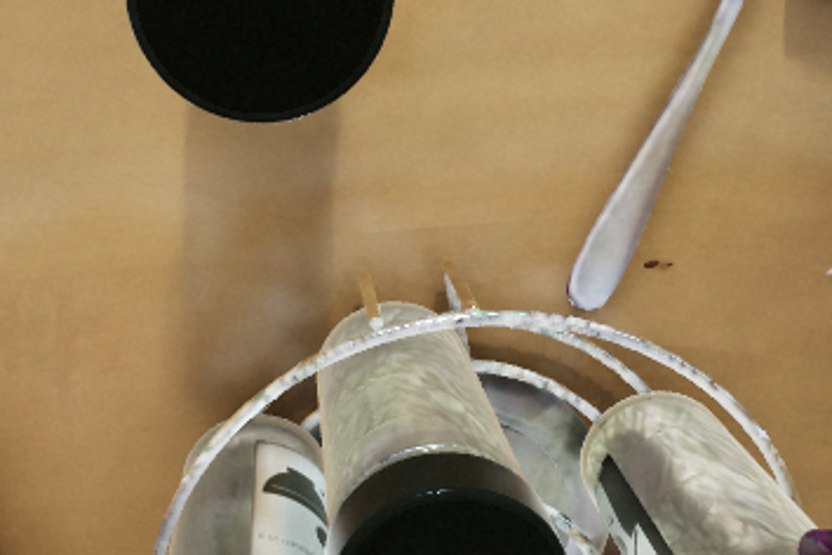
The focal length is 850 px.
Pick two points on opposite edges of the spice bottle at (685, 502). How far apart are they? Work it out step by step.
Physical size ≈ 4.0 cm
Endpoints: (623, 553), (747, 453)
Apparent size = √((747 − 623)² + (553 − 453)²) = 159 px
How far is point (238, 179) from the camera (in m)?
0.243
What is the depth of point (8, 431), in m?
0.260
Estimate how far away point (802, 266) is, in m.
0.254
